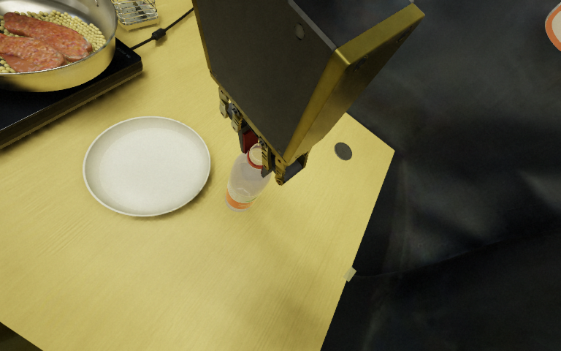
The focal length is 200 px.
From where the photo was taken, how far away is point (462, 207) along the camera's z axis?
73.9cm

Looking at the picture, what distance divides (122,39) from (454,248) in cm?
124.5

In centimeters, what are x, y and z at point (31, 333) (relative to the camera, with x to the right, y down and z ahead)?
(-35.2, 22.3, 28.6)

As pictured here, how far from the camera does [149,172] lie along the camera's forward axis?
16.08 inches

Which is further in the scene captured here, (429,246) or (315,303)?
(429,246)

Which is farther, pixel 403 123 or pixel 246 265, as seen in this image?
pixel 403 123

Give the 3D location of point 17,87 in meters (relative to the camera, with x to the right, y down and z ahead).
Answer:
(-0.406, -0.136, 0.312)

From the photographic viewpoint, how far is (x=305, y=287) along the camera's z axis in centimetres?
42.7

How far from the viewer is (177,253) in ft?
1.236

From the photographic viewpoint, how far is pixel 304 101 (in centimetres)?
8.0

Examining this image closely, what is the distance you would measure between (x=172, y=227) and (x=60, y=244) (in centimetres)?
16.1

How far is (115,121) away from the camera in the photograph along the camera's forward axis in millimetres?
428

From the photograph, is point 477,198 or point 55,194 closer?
point 55,194

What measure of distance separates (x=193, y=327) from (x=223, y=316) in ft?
0.163

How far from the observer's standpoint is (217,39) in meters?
0.107

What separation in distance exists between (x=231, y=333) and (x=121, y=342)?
0.547ft

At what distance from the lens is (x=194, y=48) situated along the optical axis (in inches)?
22.35
